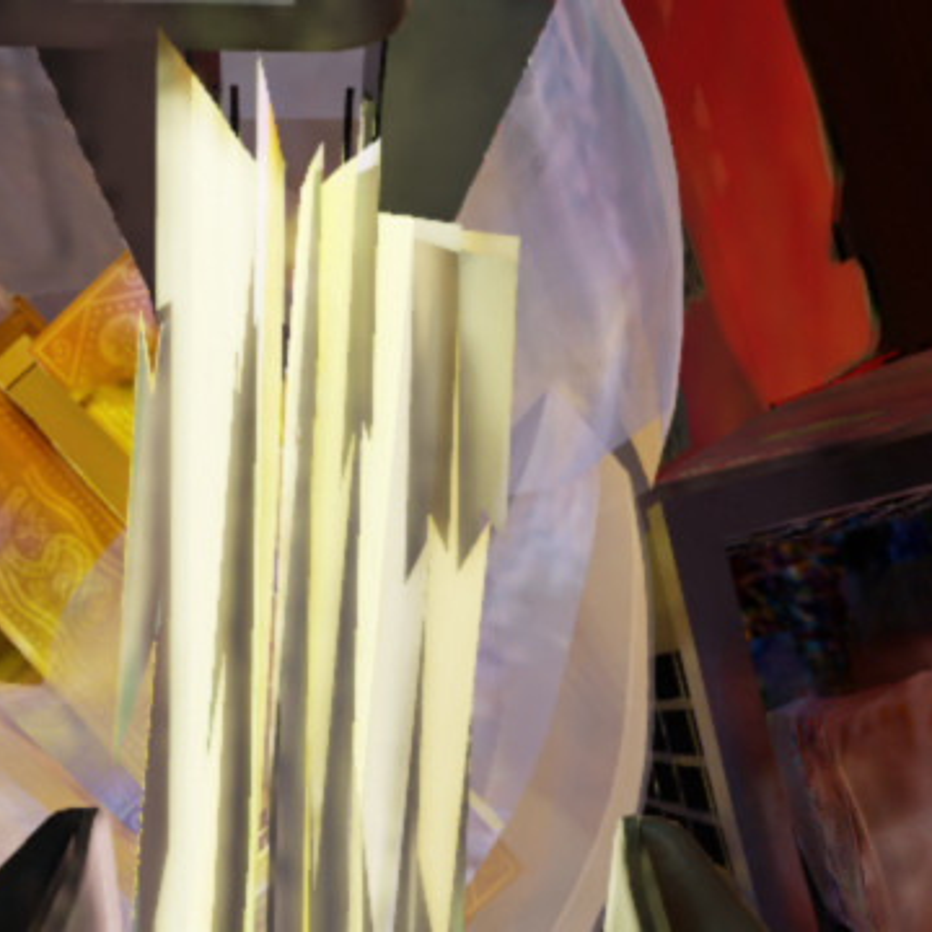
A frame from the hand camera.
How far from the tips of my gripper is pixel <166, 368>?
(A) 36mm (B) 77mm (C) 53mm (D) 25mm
(A)
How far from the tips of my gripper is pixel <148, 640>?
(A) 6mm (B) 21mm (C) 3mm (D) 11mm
(B)
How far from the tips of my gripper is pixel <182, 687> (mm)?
18mm
